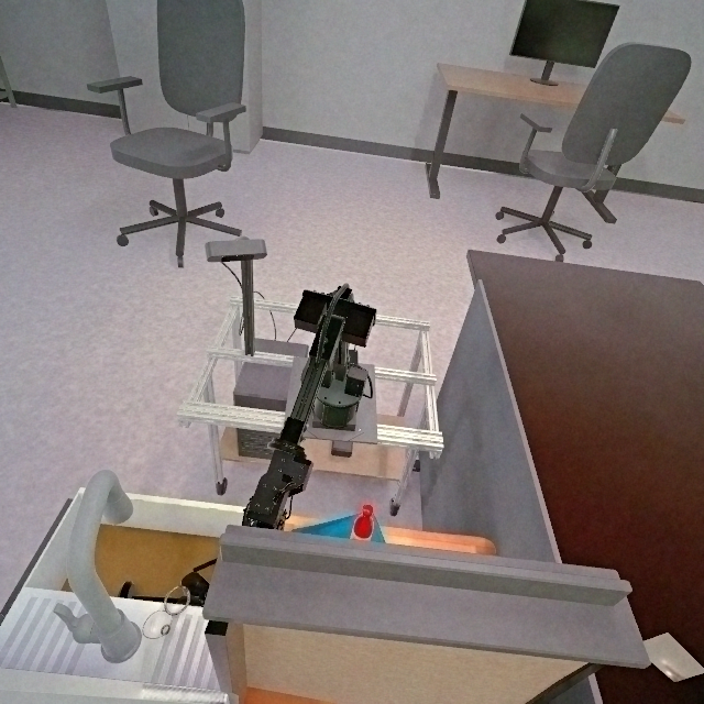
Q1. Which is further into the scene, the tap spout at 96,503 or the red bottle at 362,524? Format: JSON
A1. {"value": "red bottle"}

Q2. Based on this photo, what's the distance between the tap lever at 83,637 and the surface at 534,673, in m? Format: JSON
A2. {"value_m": 0.536}

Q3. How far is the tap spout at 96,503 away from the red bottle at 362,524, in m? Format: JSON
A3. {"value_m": 0.367}

